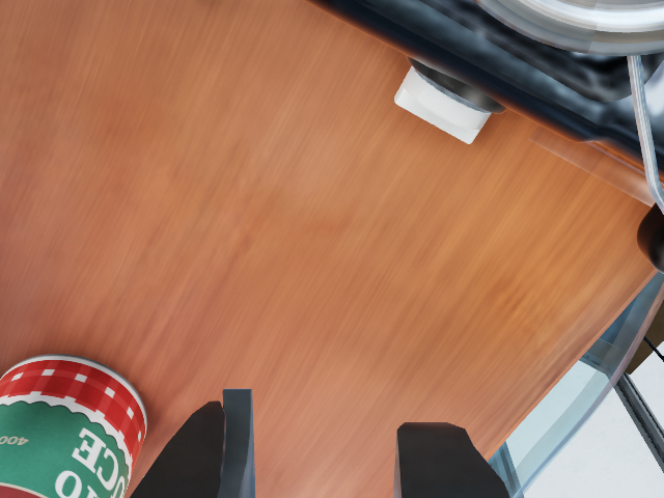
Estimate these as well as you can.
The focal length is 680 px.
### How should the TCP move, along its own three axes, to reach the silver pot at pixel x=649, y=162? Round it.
7 cm right, 4 cm up and 4 cm forward

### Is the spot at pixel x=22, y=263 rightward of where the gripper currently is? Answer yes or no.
No

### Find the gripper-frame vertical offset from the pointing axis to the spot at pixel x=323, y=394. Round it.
9 cm down

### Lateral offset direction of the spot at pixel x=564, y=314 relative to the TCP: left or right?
Right

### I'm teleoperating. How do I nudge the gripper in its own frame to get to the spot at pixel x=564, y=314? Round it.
9 cm right, 5 cm down and 12 cm forward

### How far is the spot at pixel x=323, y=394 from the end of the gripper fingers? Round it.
15 cm

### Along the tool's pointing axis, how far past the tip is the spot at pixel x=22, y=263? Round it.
12 cm

